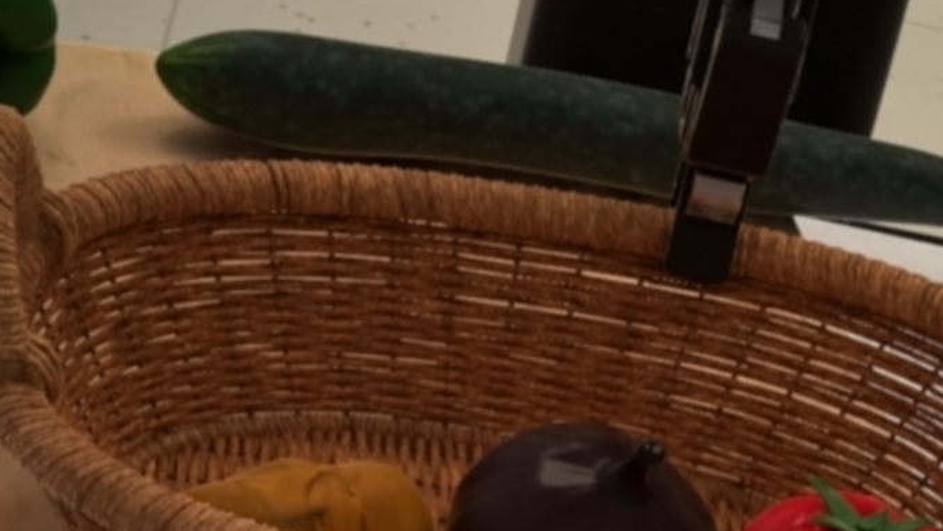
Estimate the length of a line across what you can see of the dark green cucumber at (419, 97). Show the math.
Actual size: about 3.9 cm
Edges: (411, 156), (427, 52)
Size in the image = sqrt((427 - 411)^2 + (156 - 52)^2) = 105 px
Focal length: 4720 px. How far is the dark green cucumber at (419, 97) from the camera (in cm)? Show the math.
Distance = focal length * actual size / size in the image = 4720 * 3.9 / 105 = 175.3 cm
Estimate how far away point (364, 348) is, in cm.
156.3
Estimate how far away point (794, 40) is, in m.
1.50
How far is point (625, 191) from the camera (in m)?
1.77
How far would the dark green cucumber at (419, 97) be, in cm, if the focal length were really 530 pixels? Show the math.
Distance = focal length * actual size / size in the image = 530 * 3.9 / 105 = 19.7 cm
